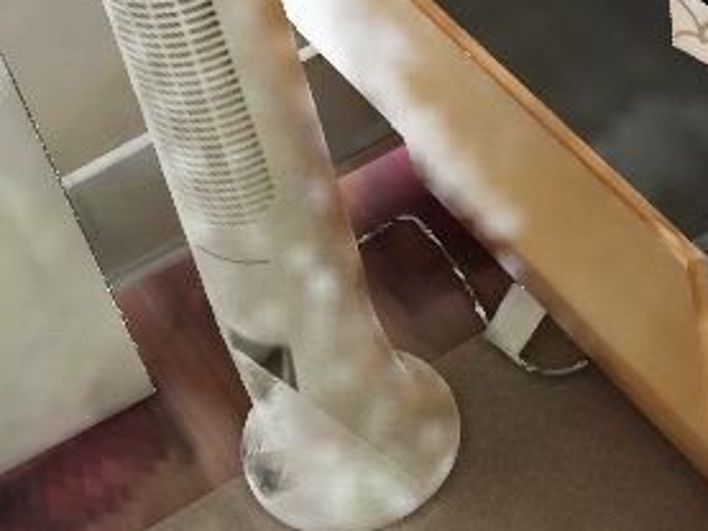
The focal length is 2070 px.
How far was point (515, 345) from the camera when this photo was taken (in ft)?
7.40

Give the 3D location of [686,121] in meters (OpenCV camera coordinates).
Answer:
(0.260, -0.113, 1.611)

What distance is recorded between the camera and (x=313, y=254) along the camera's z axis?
192.9cm

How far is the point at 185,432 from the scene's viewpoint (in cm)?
229.3

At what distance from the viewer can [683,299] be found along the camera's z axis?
53.27 inches

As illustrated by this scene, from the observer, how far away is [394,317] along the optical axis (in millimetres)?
2342

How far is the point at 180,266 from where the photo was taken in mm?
2463

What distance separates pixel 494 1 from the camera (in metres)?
1.74

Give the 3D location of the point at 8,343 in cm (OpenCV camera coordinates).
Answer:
(-36.4, 8.2, 220.8)

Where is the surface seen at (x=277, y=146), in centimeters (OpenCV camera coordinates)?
(-6.7, -10.4, 182.0)

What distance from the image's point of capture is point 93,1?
85.61 inches

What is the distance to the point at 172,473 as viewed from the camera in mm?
2259

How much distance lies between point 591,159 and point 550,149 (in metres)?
0.04
